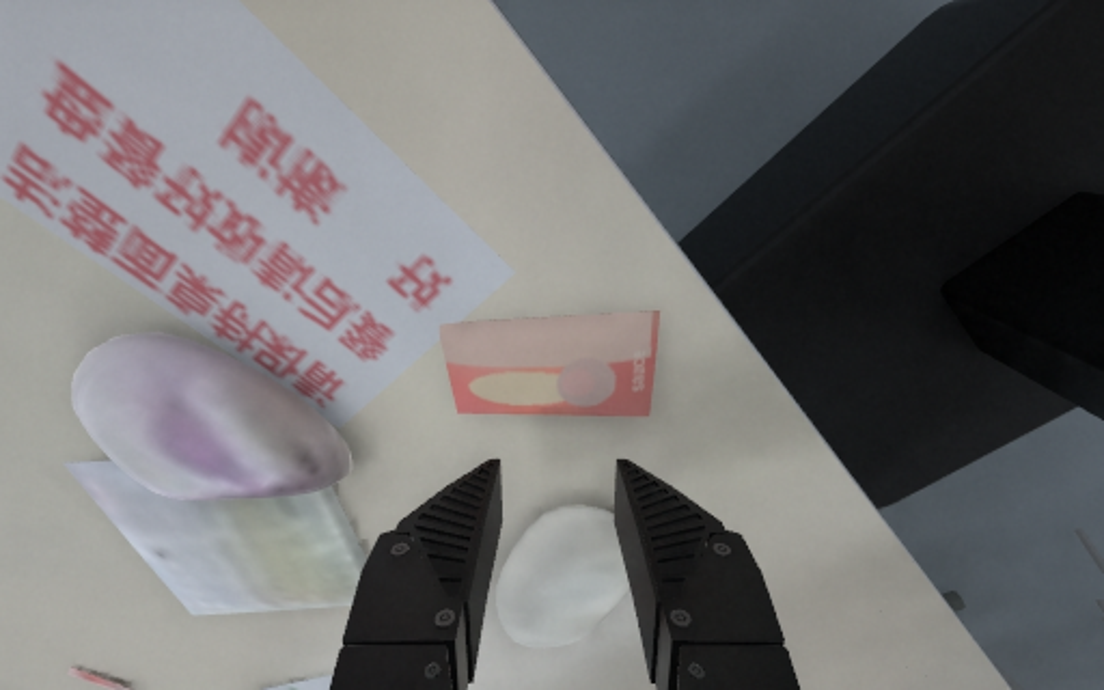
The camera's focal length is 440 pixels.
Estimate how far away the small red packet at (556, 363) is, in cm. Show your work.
True size ≈ 7.8 cm
Edge pixels: (446, 363), (654, 363)
Size in pixels = 654 - 446 = 208 px
Distance from the camera = focal length * true size / size in pixels = 440 * 7.8 / 208 = 16.5 cm
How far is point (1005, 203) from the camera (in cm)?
53.7
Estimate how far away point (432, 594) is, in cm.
10.4
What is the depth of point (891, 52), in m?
0.636
